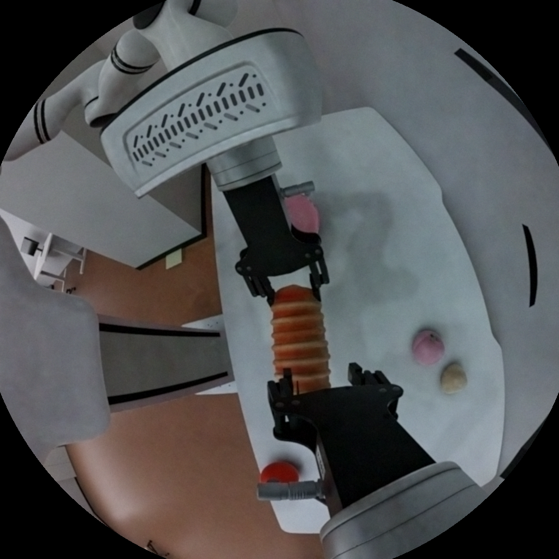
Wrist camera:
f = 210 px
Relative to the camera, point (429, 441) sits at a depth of 252mm.
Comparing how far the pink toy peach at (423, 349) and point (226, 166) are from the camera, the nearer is point (226, 166).
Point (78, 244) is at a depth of 1021mm.
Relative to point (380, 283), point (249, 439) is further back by 661mm.
